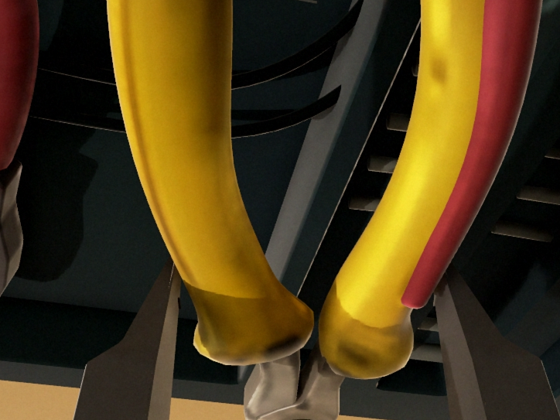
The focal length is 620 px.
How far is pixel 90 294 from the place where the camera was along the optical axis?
275 millimetres

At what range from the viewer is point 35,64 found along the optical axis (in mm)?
166

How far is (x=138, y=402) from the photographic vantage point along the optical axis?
0.105 meters

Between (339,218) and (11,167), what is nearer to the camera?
(11,167)

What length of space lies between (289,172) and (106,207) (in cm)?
7.2

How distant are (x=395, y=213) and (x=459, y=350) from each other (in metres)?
0.029

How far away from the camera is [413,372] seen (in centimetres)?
29.0

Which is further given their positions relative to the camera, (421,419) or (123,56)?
(421,419)

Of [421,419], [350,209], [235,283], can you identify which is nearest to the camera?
[235,283]

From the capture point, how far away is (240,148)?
214 millimetres

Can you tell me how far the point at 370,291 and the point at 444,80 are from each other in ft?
0.165

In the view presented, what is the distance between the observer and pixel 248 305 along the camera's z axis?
131 millimetres

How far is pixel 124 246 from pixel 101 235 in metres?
0.010

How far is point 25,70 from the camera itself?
0.534ft

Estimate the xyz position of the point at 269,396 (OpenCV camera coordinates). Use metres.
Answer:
(-0.003, 0.048, 0.161)

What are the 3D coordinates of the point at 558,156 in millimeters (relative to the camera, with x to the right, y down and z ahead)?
(89, -17, 199)

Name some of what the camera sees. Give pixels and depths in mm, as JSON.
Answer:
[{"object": "yellow red pliers", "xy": [462, 69], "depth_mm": 95}, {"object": "thin black strips", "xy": [352, 14], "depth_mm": 165}]

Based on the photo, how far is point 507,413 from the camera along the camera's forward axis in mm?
105
